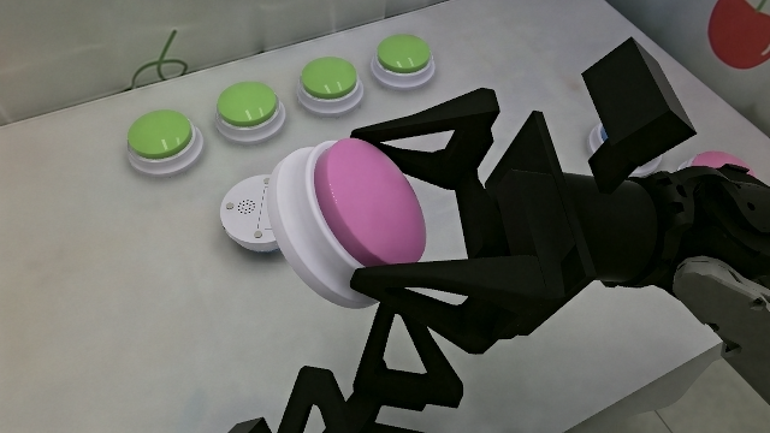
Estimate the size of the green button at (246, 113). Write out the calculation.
True size ≈ 8.4 cm
Endpoints: (215, 113), (286, 113)
Size in the image = 286 − 215 = 71 px
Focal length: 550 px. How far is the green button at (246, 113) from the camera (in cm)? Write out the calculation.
Depth = focal length × true size ÷ size in the image = 550 × 8.4 ÷ 71 = 65.1 cm
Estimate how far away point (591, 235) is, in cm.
27.0
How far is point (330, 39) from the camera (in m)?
0.790
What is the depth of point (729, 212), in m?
0.290
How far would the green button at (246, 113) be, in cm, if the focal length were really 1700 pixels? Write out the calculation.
Depth = focal length × true size ÷ size in the image = 1700 × 8.4 ÷ 71 = 201.1 cm
